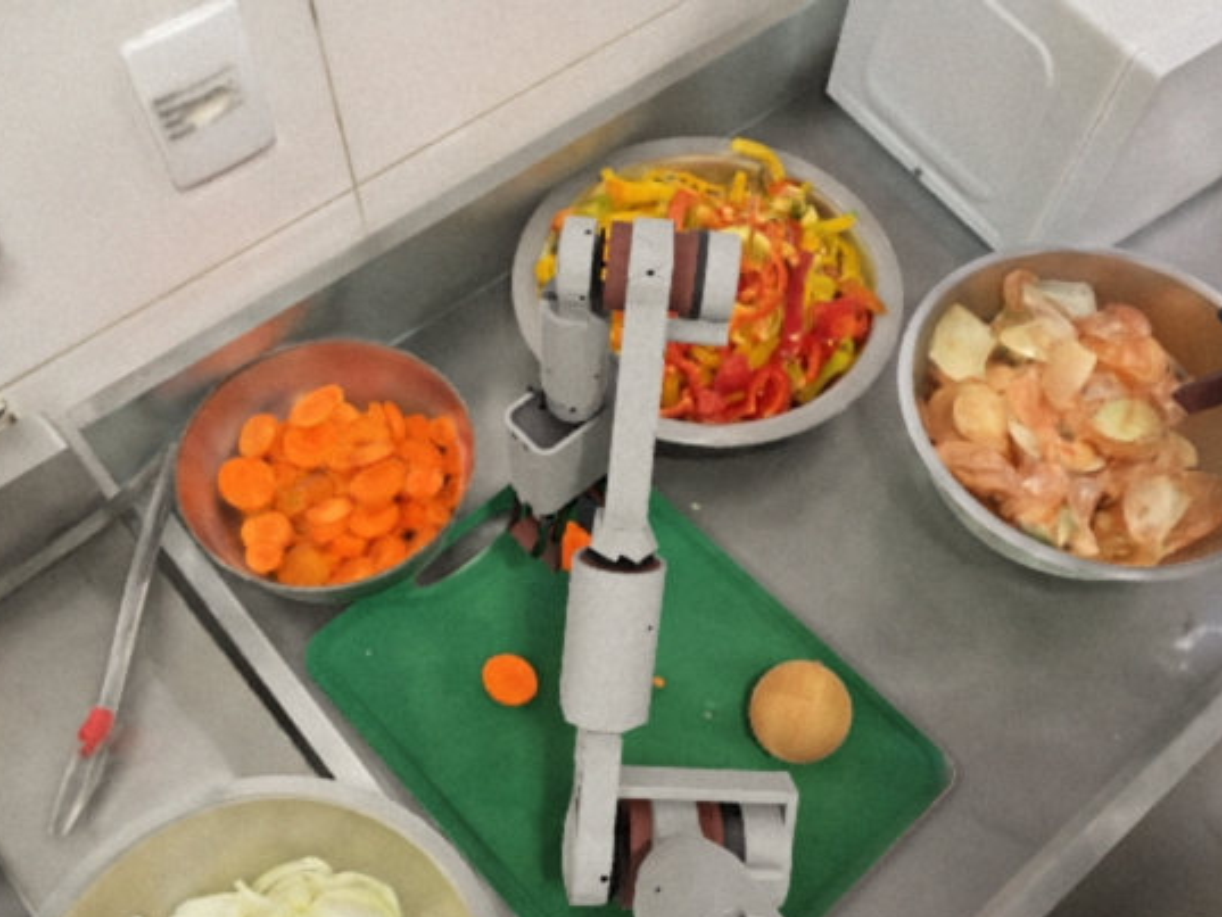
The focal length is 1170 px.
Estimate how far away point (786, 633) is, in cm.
93.7
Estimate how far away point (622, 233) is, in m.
0.59
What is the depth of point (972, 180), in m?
1.08
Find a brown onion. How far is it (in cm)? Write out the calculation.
Position in the image: (788, 708)
Opposite edges: (801, 659), (801, 762)
Size in pixels = 762 - 659 = 103 px
True size ~ 7.4 cm
Depth = focal length * true size / size in pixels = 1170 * 7.4 / 103 = 84.1 cm
